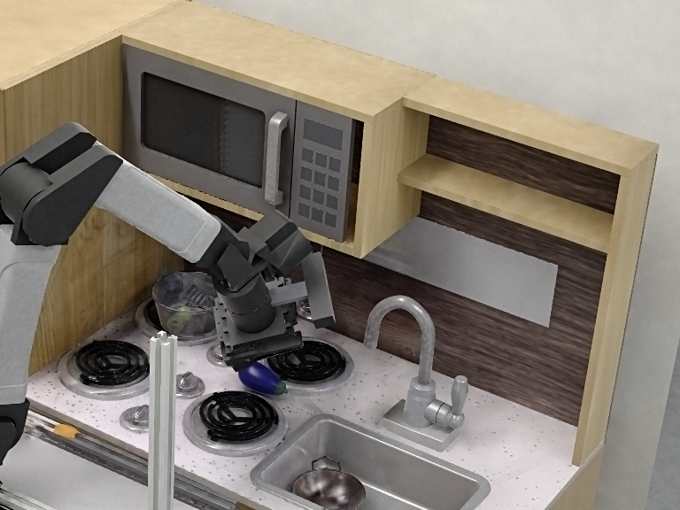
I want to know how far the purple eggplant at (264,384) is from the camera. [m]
2.20 m
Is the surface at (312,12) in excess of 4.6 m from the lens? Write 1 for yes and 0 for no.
0
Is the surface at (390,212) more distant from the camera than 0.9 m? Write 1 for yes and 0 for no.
1
